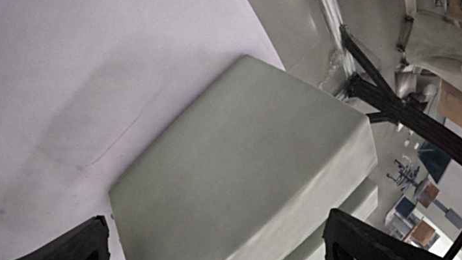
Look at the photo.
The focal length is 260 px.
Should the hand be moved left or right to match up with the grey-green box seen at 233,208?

right

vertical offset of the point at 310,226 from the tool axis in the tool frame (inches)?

down by 3.0 in

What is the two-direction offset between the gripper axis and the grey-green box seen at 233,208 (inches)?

right by 0.5 in; down by 1.7 in

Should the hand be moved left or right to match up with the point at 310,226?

right

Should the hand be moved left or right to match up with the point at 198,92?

left

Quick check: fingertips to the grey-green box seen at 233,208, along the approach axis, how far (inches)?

2.4 in

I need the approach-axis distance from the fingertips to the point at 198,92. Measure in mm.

185 mm

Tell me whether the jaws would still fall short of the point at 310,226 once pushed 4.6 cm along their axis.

yes

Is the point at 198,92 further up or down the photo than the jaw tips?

up

